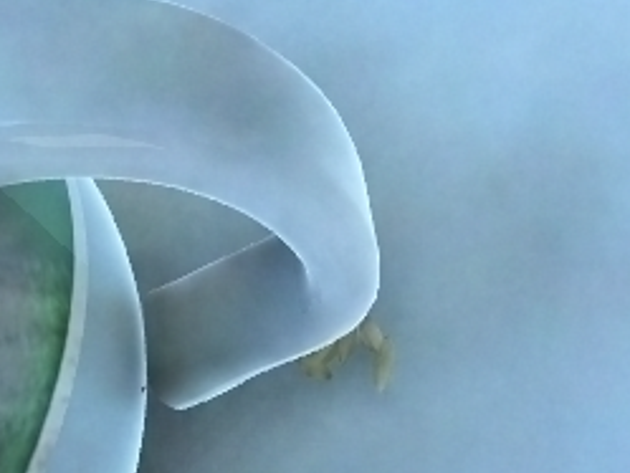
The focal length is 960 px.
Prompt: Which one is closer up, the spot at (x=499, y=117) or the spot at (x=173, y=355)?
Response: the spot at (x=173, y=355)

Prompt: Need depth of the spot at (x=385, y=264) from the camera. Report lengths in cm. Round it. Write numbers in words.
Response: fifteen centimetres

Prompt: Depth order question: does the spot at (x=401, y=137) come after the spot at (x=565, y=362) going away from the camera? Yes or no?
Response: yes

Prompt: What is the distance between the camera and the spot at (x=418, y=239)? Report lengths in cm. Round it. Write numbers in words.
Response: fifteen centimetres

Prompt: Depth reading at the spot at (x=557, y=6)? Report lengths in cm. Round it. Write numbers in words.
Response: sixteen centimetres

